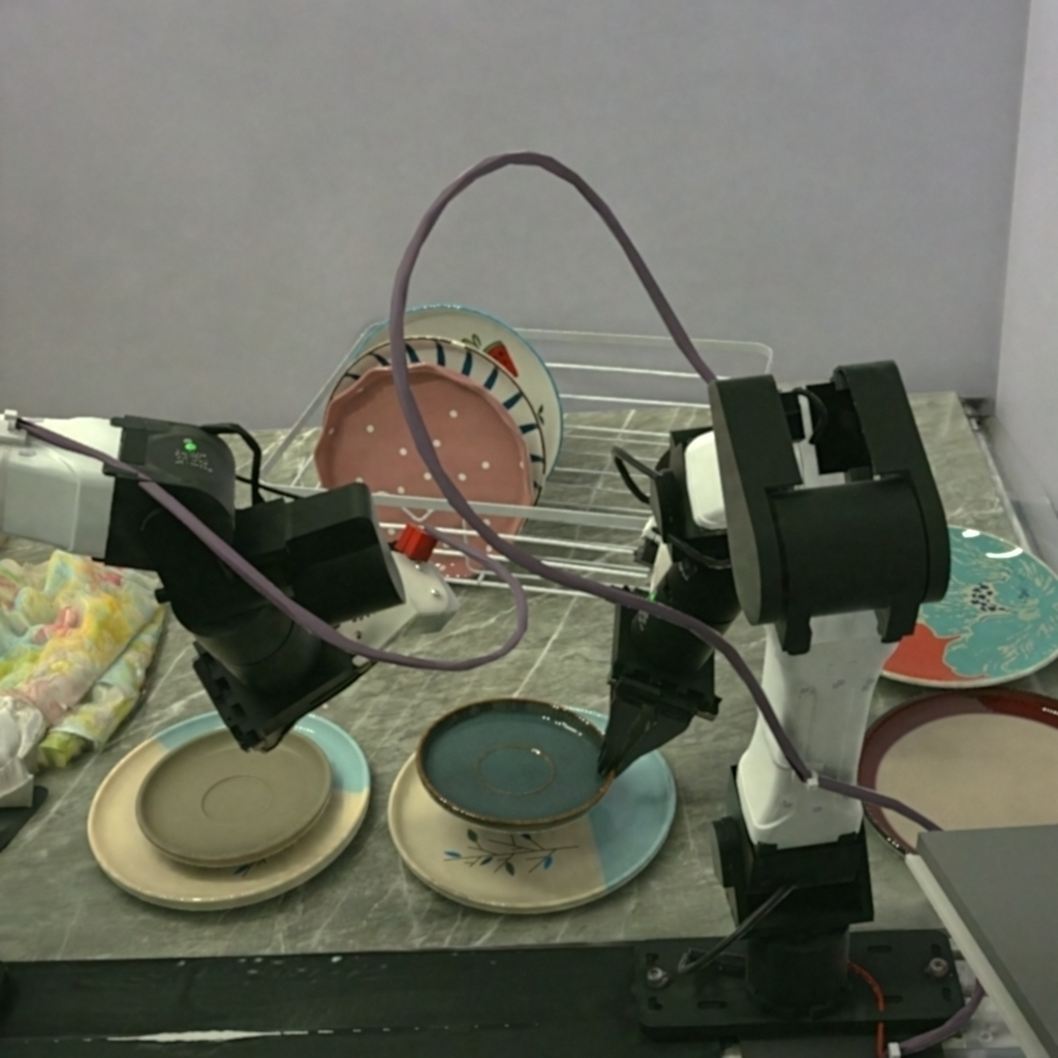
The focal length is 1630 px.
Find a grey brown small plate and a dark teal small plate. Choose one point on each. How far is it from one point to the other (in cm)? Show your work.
Grey brown small plate: pixel (229, 788), depth ~ 121.0 cm
Dark teal small plate: pixel (552, 755), depth ~ 117.5 cm
Difference across the image ~ 24.1 cm
Depth difference = 121.0 - 117.5 = 3.5 cm
Straight-line distance = sqrt(difference across the image**2 + depth difference**2) = sqrt(24.1**2 + 3.5**2) = 24.4 cm
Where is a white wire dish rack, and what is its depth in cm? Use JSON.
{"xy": [522, 511], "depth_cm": 131.4}
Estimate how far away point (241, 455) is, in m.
1.643
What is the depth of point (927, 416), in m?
1.607
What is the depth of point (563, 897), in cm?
110.9
